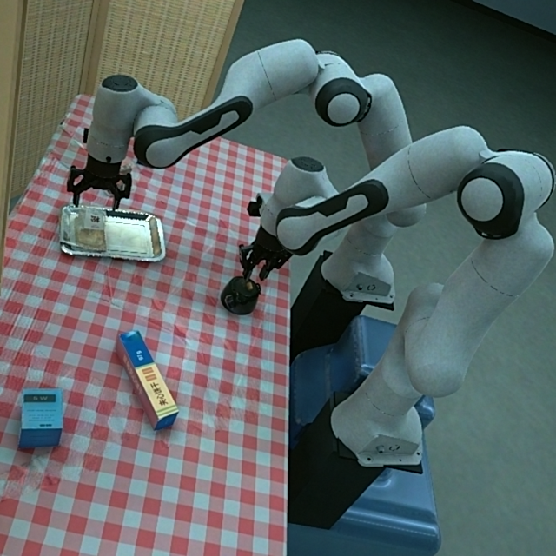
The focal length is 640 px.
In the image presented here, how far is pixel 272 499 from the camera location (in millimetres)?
1259

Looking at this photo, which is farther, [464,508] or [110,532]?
[464,508]

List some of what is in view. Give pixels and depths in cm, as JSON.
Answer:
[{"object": "silver tray", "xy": [146, 241], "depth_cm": 163.7}, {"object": "light blue box", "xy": [36, 408], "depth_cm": 114.5}, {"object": "black teapot", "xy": [235, 301], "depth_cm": 154.5}]

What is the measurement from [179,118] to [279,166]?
78.7 cm

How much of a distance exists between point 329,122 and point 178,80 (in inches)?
54.62

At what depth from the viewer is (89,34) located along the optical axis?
2313 mm

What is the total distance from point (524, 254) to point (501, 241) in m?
0.041

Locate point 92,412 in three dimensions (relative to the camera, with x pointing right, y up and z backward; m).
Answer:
(-0.361, -0.262, -1.255)

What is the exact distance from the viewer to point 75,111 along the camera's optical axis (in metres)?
1.920

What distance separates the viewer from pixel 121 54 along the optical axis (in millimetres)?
2424

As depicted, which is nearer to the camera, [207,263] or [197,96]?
[207,263]

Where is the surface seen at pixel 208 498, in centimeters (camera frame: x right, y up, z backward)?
(-13.0, -41.6, -121.5)

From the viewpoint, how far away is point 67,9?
7.057ft

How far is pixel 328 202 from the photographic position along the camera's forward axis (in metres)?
1.191

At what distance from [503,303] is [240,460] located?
1.955ft

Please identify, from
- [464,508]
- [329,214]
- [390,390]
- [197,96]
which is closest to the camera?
[329,214]

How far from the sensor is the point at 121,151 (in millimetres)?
1391

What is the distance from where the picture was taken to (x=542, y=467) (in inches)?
102.02
